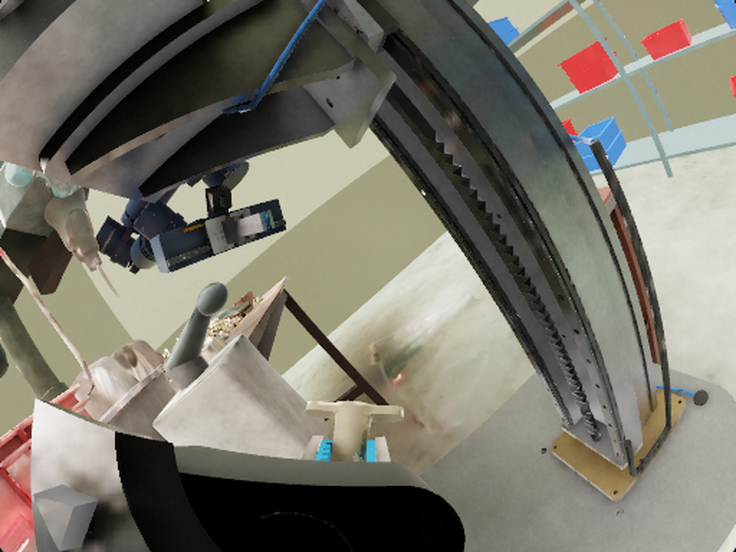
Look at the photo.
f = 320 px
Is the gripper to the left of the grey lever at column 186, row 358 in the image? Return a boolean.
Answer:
false
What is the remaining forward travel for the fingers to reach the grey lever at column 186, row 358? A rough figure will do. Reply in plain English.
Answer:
Roughly 9 cm.
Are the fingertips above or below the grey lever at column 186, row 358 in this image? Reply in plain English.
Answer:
The fingertips appear below the grey lever at column 186, row 358 in the image.
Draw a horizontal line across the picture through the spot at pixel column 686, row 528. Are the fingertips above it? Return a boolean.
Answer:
True.
